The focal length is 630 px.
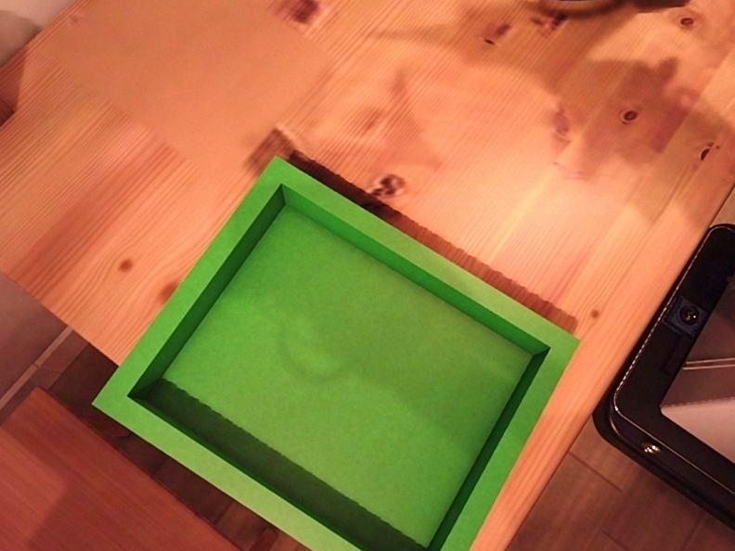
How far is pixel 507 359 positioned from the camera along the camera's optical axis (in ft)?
2.168

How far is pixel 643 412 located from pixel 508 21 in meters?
0.850

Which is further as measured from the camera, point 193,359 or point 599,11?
point 599,11

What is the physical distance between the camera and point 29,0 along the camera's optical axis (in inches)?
28.57

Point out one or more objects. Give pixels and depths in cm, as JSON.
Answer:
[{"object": "green container", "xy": [409, 385], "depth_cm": 64.9}]

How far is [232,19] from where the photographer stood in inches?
29.82

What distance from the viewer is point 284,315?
0.662m

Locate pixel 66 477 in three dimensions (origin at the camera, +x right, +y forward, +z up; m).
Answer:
(-0.425, 0.897, -0.285)

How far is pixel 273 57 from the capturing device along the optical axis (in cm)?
74.6

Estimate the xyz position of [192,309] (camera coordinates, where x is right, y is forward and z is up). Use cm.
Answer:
(-16.8, 60.8, -3.2)

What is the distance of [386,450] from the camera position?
2.070 feet

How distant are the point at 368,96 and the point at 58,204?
1.195 ft

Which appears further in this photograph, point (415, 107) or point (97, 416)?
point (97, 416)

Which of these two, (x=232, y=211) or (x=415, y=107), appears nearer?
(x=232, y=211)

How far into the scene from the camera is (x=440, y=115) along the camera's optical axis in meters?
0.737

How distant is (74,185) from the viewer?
693 mm

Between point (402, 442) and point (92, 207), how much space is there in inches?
16.32

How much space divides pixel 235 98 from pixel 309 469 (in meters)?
0.420
